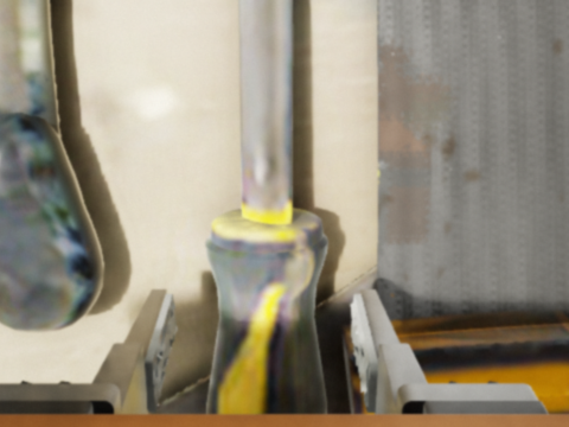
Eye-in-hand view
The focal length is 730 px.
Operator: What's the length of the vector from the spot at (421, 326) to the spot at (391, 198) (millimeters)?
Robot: My estimate is 46 millimetres.
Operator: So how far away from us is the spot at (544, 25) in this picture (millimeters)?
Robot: 213 millimetres, roughly.
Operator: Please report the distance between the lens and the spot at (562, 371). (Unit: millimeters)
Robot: It's roughly 236 millimetres from the lens.
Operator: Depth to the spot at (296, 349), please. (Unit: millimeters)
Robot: It's roughly 222 millimetres from the lens.
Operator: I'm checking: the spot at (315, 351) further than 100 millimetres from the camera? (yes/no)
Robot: yes
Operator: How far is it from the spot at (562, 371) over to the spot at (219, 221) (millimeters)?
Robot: It's about 120 millimetres.
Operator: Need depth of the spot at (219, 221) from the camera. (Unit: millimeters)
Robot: Depth: 222 millimetres.
